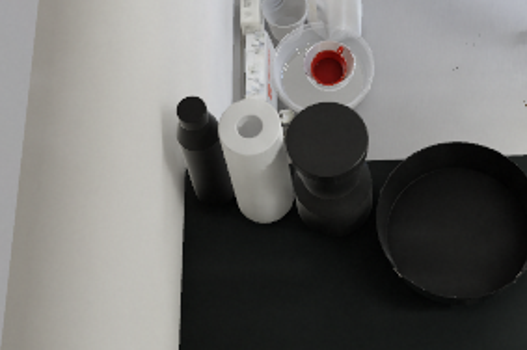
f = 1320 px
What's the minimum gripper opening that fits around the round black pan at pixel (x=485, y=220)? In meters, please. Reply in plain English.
The width across the round black pan at pixel (x=485, y=220) works out to 0.27 metres.
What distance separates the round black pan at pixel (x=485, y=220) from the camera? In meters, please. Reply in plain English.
The distance from the camera to the round black pan at pixel (x=485, y=220) is 2.27 metres.
